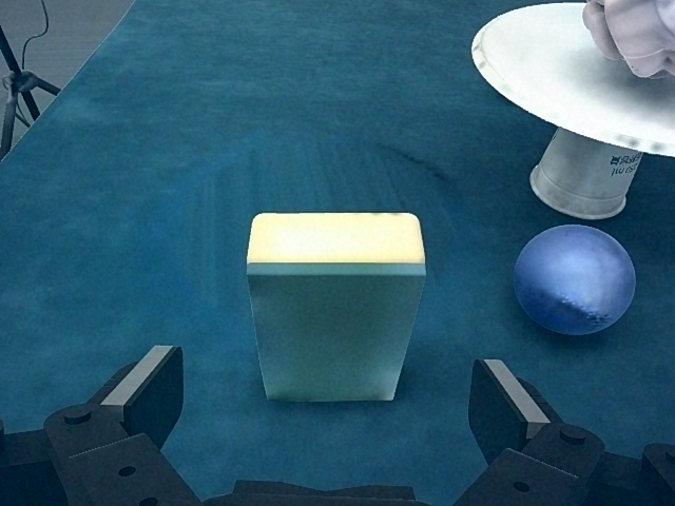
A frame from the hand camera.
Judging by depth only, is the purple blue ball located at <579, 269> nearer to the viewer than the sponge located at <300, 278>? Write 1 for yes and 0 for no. 0
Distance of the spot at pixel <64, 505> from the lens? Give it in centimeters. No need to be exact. Roughly 10 cm
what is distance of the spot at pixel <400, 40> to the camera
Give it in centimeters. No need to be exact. Roughly 58 cm
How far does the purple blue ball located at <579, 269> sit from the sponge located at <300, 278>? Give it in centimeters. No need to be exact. Roughly 15 cm
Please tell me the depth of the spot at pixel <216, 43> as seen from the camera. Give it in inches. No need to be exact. Roughly 22 in
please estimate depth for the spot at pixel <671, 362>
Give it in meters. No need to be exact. Roughly 0.28 m
